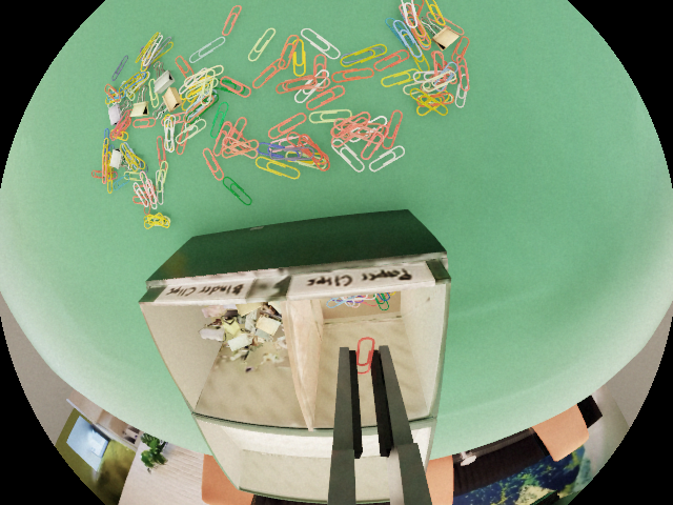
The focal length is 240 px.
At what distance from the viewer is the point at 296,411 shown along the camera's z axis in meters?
0.128

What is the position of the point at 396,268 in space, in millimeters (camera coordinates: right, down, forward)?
(27, 7, 103)

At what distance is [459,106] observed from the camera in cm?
12.6

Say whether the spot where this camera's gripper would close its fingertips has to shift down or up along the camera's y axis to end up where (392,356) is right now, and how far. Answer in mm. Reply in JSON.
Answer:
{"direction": "down", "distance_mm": 31}

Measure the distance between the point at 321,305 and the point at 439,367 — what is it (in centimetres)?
11.8

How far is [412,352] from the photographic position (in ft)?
0.523

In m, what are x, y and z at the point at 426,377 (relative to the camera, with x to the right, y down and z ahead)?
(0.055, 0.076, 0.123)

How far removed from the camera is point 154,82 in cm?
10.8

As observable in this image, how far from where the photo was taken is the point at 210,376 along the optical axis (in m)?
0.155

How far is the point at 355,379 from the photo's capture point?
0.081 m

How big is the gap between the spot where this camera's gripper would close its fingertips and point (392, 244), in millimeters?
57

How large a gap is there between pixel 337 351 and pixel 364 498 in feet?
0.492

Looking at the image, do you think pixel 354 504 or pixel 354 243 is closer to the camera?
pixel 354 504

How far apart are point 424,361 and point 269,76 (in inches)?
8.16

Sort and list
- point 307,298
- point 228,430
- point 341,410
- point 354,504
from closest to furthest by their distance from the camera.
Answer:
1. point 354,504
2. point 341,410
3. point 307,298
4. point 228,430

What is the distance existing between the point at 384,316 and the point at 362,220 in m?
0.095

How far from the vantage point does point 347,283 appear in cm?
9.9

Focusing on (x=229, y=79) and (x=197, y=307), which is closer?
(x=229, y=79)

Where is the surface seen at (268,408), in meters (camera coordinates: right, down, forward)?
(-0.046, 0.106, 0.131)

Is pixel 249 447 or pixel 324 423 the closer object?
pixel 324 423

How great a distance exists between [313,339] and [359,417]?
98 millimetres

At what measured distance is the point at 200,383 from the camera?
0.143 meters

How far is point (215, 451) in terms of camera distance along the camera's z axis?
5.15 inches

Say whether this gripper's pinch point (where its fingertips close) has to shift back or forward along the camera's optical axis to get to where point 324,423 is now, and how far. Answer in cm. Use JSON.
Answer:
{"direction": "forward", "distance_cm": 2.2}

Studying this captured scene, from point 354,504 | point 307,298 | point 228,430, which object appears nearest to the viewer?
point 354,504

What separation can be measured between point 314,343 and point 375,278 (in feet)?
0.296

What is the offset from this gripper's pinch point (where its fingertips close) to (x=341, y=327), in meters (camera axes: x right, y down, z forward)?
(-0.008, 0.018, 0.098)
